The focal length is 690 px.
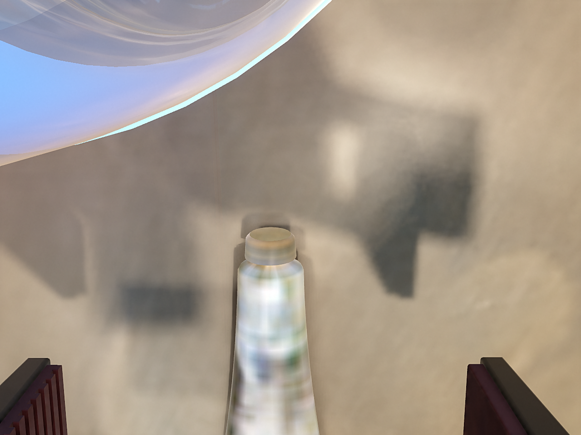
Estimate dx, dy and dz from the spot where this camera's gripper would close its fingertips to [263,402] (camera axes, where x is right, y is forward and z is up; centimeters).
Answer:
(-0.2, 3.8, -1.5)

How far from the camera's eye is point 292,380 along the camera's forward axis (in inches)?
7.47

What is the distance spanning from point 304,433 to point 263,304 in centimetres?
4.9

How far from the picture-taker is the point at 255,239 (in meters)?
0.178

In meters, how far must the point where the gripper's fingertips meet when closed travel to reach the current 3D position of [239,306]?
0.031

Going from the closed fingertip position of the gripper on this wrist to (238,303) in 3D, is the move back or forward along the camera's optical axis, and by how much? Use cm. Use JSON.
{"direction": "forward", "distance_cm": 2.8}

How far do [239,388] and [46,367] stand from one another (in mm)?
67

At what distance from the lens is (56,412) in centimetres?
13.8

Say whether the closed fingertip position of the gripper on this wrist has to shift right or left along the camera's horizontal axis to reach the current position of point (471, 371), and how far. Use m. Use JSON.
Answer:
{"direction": "right", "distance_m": 0.042}

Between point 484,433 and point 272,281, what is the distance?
67 mm

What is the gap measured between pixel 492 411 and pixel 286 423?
0.087 m

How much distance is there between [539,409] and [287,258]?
0.077 metres

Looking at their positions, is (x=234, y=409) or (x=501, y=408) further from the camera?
(x=234, y=409)

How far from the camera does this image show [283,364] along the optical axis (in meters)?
0.186

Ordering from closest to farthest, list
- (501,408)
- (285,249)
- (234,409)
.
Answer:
(501,408), (285,249), (234,409)

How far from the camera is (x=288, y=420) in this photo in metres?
0.198

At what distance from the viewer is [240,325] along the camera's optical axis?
0.604 ft

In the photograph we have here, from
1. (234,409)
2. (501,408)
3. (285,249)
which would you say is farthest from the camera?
(234,409)

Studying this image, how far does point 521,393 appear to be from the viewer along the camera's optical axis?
0.127m

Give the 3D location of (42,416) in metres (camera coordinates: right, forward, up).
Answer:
(-0.048, 0.132, -0.038)

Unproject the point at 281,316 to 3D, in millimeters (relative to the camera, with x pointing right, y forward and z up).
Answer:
(-2, 179, -26)

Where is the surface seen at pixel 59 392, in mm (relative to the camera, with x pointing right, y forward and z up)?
(-47, 140, -36)

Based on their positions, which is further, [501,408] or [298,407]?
[298,407]

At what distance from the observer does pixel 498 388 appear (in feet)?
0.429

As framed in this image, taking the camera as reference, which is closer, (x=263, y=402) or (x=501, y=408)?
(x=501, y=408)

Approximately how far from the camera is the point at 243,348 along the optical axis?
18.6 cm
